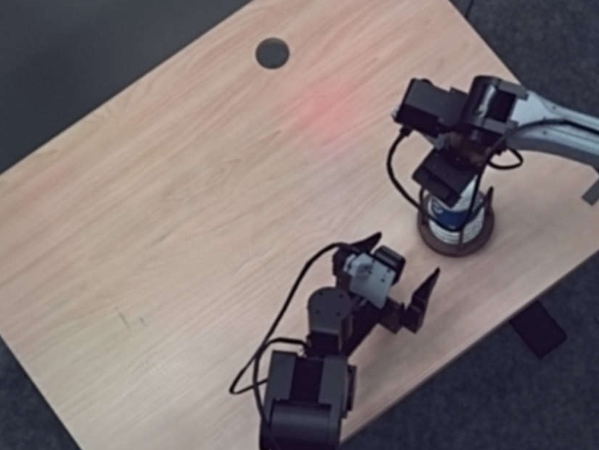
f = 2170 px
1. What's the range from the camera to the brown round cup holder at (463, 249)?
2.99 meters
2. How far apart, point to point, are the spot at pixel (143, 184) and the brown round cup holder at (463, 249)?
0.46 meters
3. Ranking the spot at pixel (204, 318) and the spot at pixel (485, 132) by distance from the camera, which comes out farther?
the spot at pixel (204, 318)
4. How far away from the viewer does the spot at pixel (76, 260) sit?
3.04 meters
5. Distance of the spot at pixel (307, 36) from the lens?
3.13 meters
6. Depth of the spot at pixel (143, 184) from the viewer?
3.07 meters
